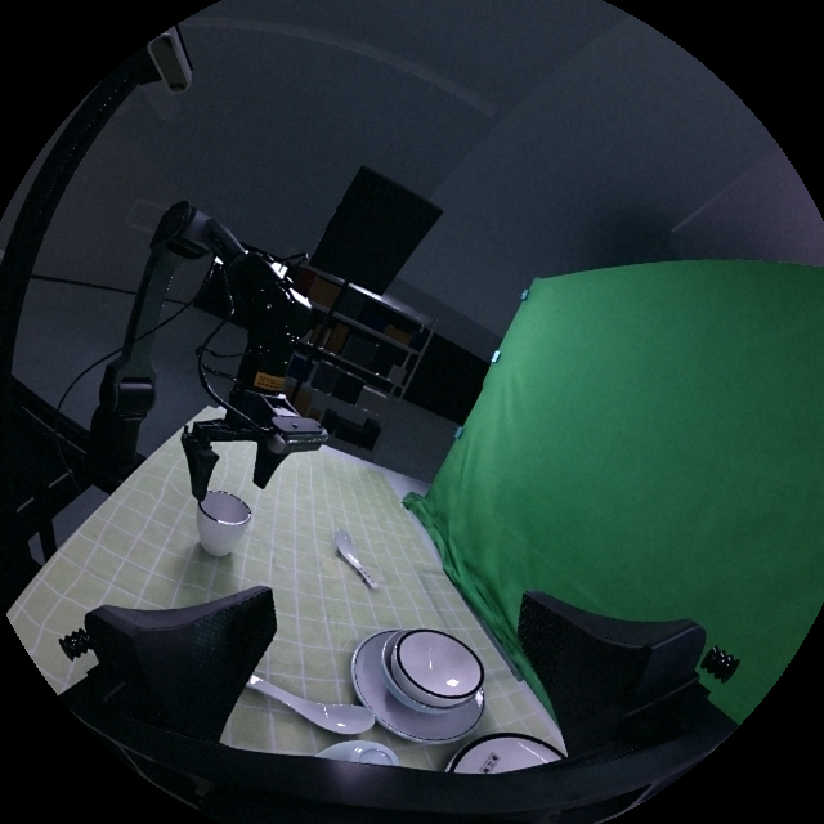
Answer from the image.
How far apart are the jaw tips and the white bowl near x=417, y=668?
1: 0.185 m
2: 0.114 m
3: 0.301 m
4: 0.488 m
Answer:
3
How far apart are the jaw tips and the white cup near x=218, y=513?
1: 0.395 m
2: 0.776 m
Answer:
1
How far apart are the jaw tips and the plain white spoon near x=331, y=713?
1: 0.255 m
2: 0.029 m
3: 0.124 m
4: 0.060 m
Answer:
1
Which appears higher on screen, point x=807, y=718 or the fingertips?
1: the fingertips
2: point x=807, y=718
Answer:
1
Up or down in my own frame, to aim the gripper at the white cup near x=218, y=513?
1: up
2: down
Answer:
2
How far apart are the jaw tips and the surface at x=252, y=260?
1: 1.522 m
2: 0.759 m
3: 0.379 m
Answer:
3
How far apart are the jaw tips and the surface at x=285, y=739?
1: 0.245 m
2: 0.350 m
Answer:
1
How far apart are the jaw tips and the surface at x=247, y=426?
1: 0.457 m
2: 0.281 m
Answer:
2
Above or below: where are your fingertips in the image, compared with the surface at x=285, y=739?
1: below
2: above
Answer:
2
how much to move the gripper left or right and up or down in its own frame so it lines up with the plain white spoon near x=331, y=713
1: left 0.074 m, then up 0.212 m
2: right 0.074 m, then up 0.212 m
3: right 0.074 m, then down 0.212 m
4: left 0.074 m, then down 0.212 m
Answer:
4
